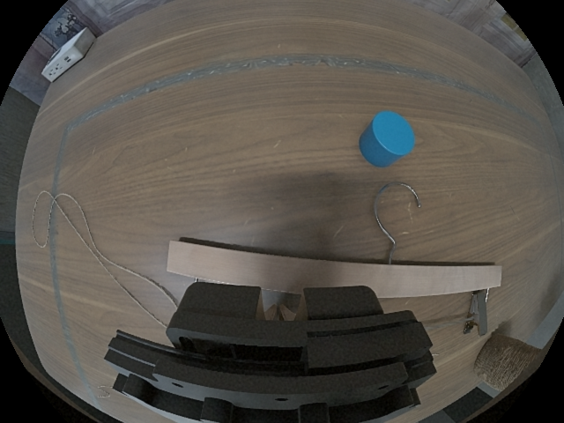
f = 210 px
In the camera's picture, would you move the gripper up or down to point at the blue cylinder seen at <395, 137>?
To point straight at the blue cylinder seen at <395, 137>, the robot's hand shifts in its camera picture up.
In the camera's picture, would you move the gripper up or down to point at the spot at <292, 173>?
To point straight at the spot at <292, 173>, the robot's hand shifts in its camera picture up.
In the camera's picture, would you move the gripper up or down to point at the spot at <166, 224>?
To point straight at the spot at <166, 224>, the robot's hand shifts in its camera picture up.
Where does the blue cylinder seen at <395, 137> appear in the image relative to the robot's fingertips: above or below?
The blue cylinder seen at <395, 137> appears above the robot's fingertips in the image.
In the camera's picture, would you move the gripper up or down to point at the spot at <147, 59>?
To point straight at the spot at <147, 59>, the robot's hand shifts in its camera picture up.
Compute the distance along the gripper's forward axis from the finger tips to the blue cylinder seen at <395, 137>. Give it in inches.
In the gripper's forward direction, the gap from the tips to the blue cylinder seen at <395, 137> measures 1.7 inches.
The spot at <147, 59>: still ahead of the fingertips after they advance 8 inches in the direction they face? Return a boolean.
false
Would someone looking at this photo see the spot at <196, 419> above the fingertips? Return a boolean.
False.
